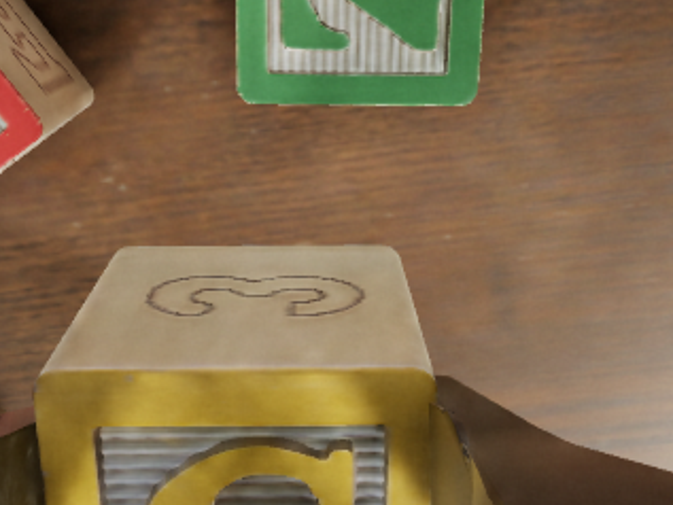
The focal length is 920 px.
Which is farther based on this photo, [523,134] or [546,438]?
[523,134]

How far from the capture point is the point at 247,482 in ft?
0.23

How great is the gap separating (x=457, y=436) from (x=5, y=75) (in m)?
0.08

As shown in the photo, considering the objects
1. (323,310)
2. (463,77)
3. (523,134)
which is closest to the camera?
(323,310)

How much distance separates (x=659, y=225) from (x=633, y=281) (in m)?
0.01

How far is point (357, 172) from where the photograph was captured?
14.7 centimetres

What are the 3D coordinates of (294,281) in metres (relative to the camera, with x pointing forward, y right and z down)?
(0.083, -0.004, 0.003)

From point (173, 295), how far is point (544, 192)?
86mm

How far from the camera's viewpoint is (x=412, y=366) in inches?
2.62

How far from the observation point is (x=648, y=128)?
14.7 cm

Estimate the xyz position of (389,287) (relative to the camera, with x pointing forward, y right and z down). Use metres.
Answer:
(0.082, 0.005, 0.003)

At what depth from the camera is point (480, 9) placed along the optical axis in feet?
0.36

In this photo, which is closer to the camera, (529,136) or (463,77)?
(463,77)

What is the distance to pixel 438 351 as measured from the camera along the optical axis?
0.516 feet

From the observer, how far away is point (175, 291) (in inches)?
3.18

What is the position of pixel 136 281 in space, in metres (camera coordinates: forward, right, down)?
(0.083, -0.018, 0.003)

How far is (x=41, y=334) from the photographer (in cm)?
15.4

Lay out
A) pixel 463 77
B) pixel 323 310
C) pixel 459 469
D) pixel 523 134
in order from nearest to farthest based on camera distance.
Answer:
1. pixel 459 469
2. pixel 323 310
3. pixel 463 77
4. pixel 523 134

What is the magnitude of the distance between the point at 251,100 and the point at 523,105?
51 millimetres

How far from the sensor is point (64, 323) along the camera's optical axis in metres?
0.15

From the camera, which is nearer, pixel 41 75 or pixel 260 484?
pixel 260 484

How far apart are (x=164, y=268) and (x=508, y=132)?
0.08 m

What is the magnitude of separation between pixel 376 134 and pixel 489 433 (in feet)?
0.29
